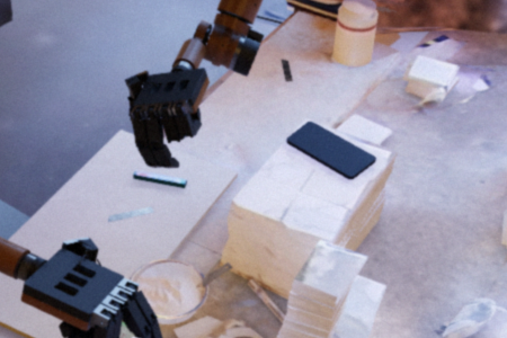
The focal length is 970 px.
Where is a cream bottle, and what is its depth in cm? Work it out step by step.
Position in the image: (354, 54)
Opposite edges: (335, 34), (373, 40)
Span in pixels = sqrt((373 - 335)^2 + (40 - 34)^2) = 38 px
Real span: about 9.6 cm
Depth = focal length * real span / span in pixels = 970 * 9.6 / 38 = 245.1 cm
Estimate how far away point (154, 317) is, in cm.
156.4
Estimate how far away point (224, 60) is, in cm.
209.0
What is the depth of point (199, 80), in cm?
192.6
